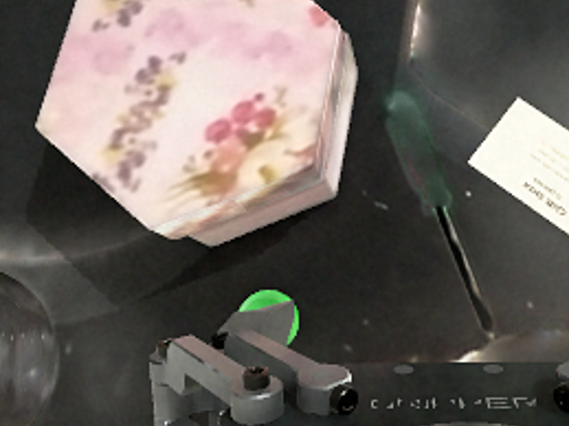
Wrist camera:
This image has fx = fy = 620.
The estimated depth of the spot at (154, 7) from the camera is 31.3 cm.
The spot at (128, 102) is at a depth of 30.4 cm.
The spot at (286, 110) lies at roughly 28.6 cm from the camera.
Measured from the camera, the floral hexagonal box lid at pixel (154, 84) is 30.3 cm away.
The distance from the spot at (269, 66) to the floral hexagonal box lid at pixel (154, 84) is 5.5 cm.
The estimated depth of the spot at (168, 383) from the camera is 15.7 cm.
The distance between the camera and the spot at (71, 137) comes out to 30.6 cm.
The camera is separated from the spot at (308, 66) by 28.9 cm.
